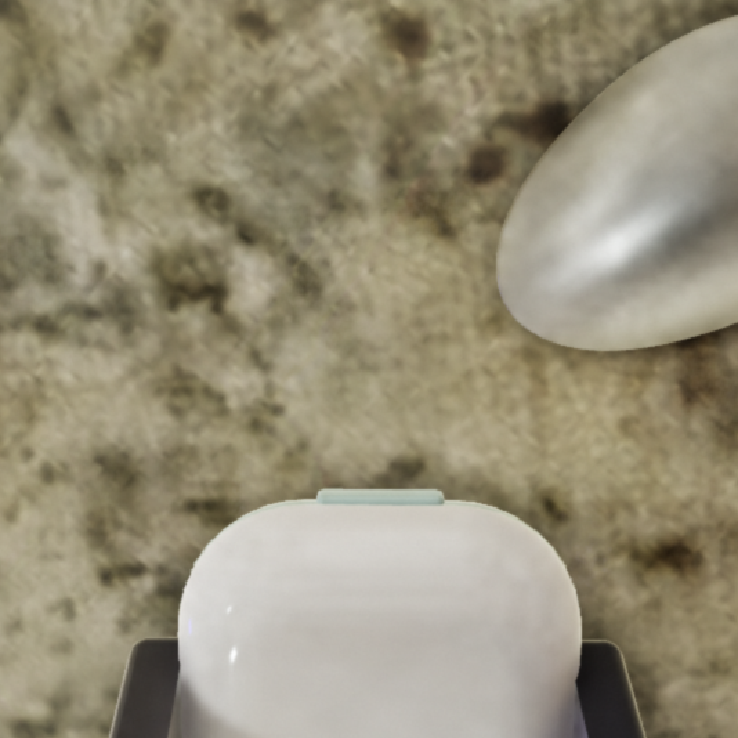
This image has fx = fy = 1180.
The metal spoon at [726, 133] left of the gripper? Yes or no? no
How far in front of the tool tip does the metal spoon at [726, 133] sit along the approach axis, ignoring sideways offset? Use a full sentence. Measured along the approach axis, the fingertips are short of the metal spoon at [726, 133] by 0.9 inches.
